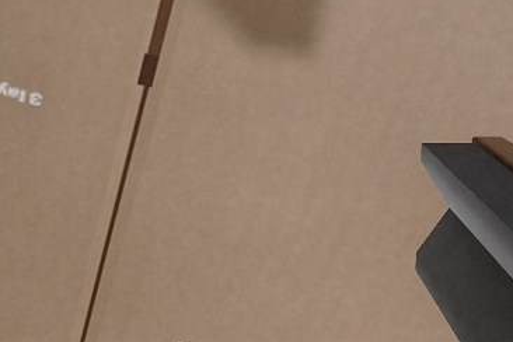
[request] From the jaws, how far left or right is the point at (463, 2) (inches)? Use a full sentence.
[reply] The side-to-side move that centers the gripper on the point at (463, 2) is 2.3 in to the right.
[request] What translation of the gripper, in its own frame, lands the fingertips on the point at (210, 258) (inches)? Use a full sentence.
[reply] The gripper should go 0.4 in to the right, 1.3 in down and 1.7 in forward.
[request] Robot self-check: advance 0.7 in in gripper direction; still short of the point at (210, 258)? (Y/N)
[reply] Y
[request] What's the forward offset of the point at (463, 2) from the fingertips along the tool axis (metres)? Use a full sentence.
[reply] Measured along the approach axis, the fingertips are short of the point at (463, 2) by 0.026 m.
